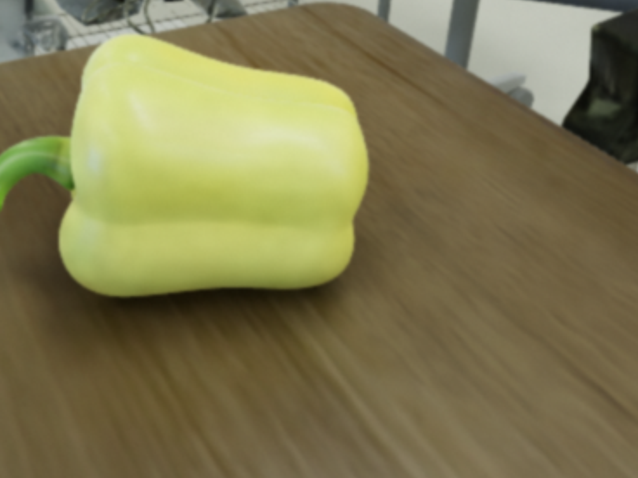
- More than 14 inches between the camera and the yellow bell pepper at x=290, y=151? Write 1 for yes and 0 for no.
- 0
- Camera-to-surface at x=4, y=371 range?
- 5.8 inches
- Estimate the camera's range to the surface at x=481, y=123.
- 9.1 inches
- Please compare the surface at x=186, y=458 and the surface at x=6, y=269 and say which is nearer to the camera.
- The surface at x=186, y=458
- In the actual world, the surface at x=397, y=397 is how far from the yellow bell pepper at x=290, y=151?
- 1.9 inches
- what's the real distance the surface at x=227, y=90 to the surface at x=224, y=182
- 0.8 inches
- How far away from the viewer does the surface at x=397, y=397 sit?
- 5.9 inches
